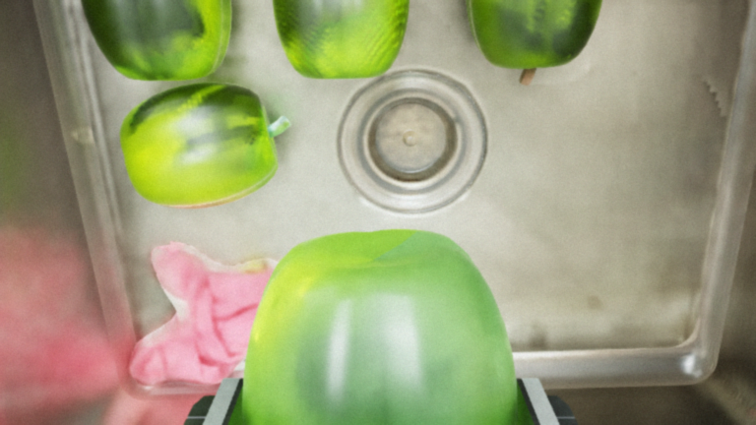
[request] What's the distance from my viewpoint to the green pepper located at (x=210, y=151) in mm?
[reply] 385
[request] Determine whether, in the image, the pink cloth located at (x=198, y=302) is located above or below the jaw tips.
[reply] above
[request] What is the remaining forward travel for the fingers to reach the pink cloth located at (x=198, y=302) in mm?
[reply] 286
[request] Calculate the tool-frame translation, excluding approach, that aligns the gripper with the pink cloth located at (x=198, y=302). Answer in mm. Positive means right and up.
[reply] -145, -95
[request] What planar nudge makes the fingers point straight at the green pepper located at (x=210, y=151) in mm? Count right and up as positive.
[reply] -107, +40
